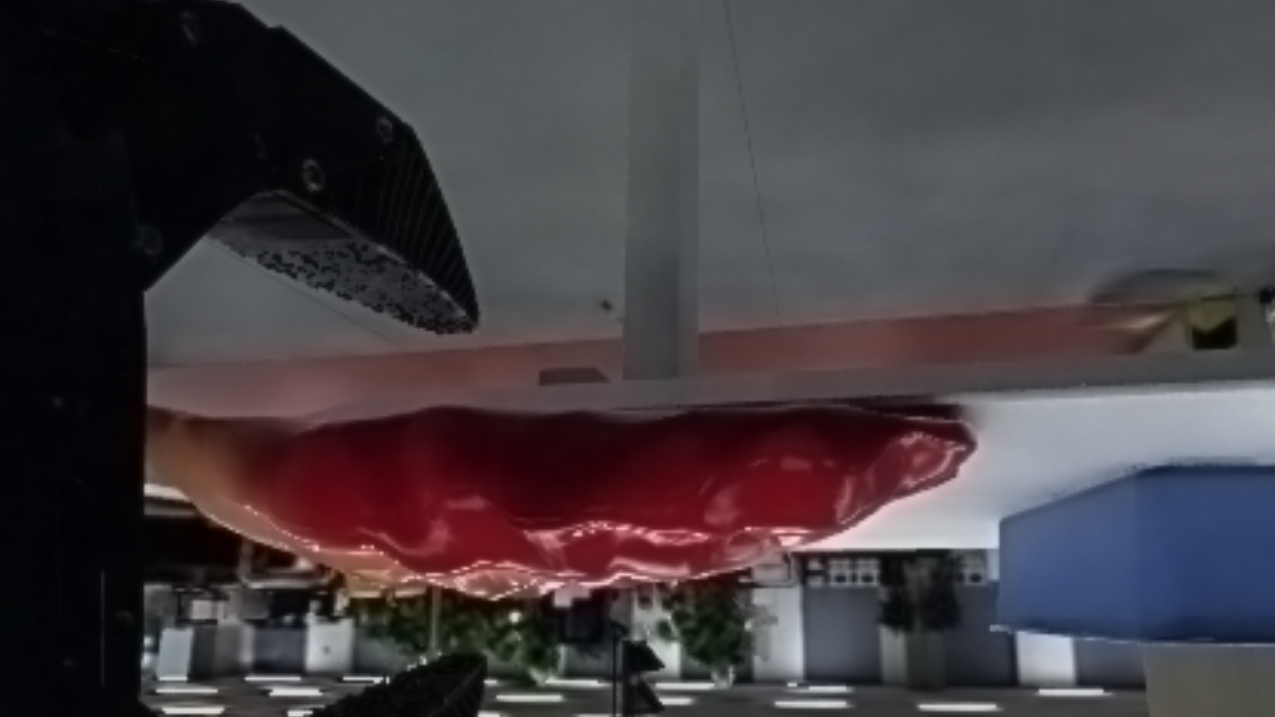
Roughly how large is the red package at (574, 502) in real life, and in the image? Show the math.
True size ≈ 19.5 cm
Edge pixels: (193, 502), (888, 502)
Size in pixels = 888 − 193 = 695 px
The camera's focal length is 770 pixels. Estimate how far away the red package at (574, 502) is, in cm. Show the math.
Depth = focal length × true size ÷ size in pixels = 770 × 19.5 ÷ 695 = 21.6 cm
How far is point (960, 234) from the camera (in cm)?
184.5
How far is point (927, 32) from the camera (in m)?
1.178
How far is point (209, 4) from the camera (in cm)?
10.0
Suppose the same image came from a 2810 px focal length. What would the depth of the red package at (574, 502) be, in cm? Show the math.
Depth = focal length × true size ÷ size in pixels = 2810 × 19.5 ÷ 695 = 78.8 cm
